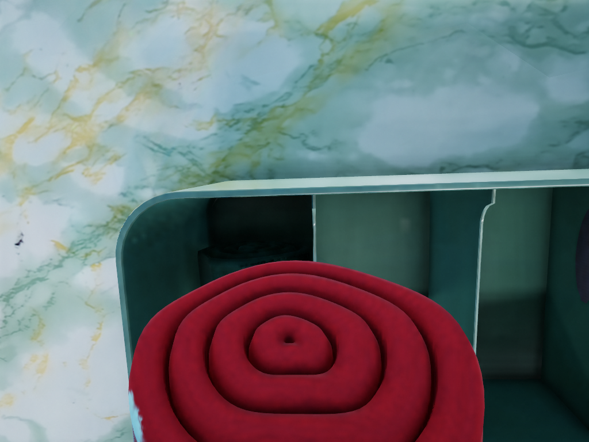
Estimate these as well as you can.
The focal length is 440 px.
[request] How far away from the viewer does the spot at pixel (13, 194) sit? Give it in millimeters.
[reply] Approximately 233 mm
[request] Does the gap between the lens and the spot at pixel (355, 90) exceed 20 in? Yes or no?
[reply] No
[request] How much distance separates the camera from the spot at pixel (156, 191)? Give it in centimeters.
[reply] Approximately 22.9 cm
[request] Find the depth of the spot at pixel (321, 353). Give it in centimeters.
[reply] Approximately 6.2 cm
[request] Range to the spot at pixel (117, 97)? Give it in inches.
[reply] Approximately 8.7 in
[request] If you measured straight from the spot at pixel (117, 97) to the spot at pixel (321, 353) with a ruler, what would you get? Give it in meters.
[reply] Approximately 0.201 m
